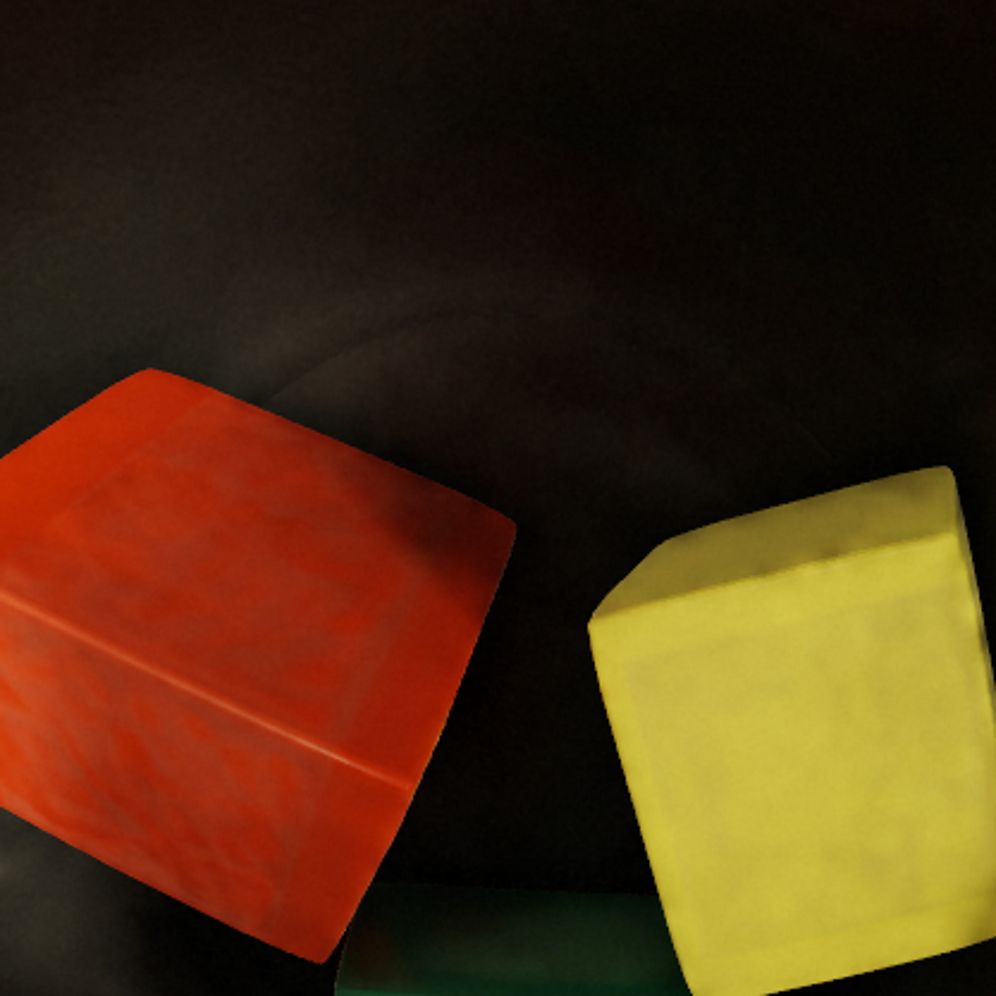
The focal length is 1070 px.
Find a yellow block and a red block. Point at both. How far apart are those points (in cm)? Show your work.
Yellow block: pixel (841, 794), depth ≈ 7.6 cm
Red block: pixel (127, 619), depth ≈ 6.6 cm
Offset in the image plane ≈ 5.0 cm
Depth offset = 7.6 - 6.6 = 1.0 cm
Straight-line distance = √(offset in the image plane² + depth offset²) = √(5.0² + 1.0²) = 5.1 cm
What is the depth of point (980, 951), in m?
0.107
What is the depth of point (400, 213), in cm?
9.4
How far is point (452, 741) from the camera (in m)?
0.106
